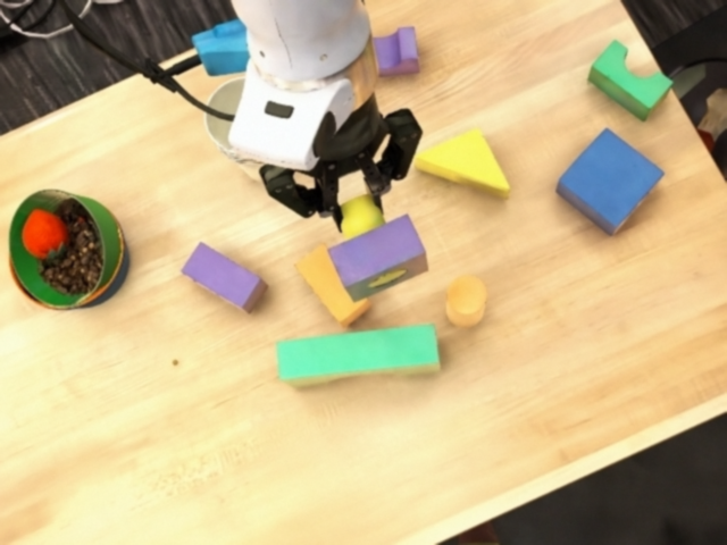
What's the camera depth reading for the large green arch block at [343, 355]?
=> 90.2cm.
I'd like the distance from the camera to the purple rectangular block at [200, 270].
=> 97.3cm.
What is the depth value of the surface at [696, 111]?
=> 167.9cm.
